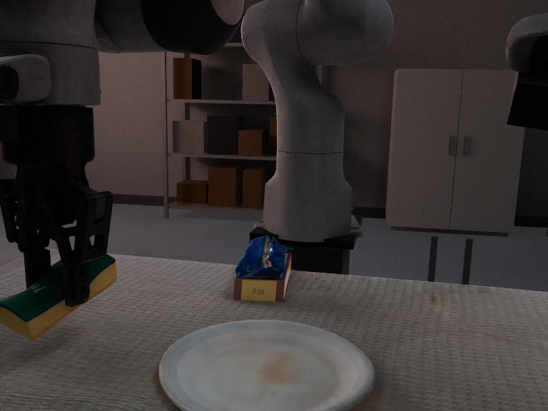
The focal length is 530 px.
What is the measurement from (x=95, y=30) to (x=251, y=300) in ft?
1.07

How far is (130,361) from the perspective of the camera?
461mm

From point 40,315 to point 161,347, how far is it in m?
0.11

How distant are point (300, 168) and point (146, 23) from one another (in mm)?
432

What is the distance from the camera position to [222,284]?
66.1 centimetres

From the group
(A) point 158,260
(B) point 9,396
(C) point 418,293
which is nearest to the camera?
(B) point 9,396

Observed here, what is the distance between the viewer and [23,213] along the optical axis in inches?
18.21

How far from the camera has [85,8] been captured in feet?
1.40

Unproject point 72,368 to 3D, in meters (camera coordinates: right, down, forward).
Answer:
(-0.170, 0.138, 0.447)

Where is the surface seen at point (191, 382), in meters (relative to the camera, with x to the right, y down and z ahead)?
(-0.066, 0.142, 0.424)

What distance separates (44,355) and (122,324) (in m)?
0.09

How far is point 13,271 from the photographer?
0.69 metres

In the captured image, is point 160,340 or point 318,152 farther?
point 318,152

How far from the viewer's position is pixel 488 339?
1.712 ft

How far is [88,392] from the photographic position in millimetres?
408

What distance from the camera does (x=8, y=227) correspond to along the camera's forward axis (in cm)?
49.0

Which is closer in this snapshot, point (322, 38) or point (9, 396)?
point (9, 396)
